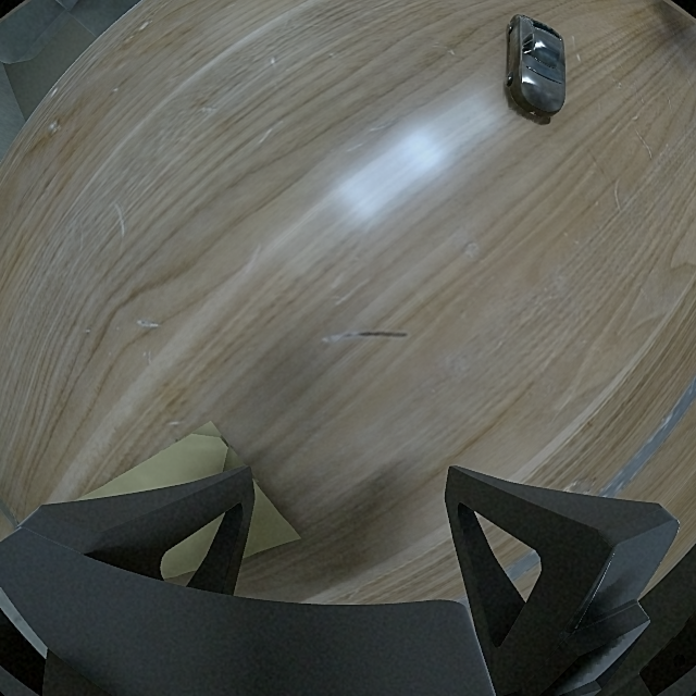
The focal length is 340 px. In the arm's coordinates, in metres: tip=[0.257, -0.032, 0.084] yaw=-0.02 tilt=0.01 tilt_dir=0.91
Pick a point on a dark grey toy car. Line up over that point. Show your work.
Dark grey toy car: pixel (544, 69)
Spot straight below the gripper: (348, 426)
Gap right in the picture ≈ 0.099 m
Gap up in the picture ≈ 0.186 m
Picture right, in the arm's axes = (cos(yaw), sin(yaw)) = (cos(-0.02), sin(-0.02)) = (1.000, -0.020)
Picture up, in the arm's axes = (-sin(yaw), cos(yaw)) = (0.020, 1.000)
Move = gap right · picture right + gap up · picture up = 0.099 · (1.000, -0.020) + 0.186 · (0.020, 1.000) = (0.103, 0.184) m
New position = tip + move = (0.257, -0.032) + (0.103, 0.184) = (0.360, 0.152) m
Length of the move = √(0.103² + 0.184²) = 0.211 m
Already lined up (within 0.02 m)? 0.211 ≥ 0.02, so no
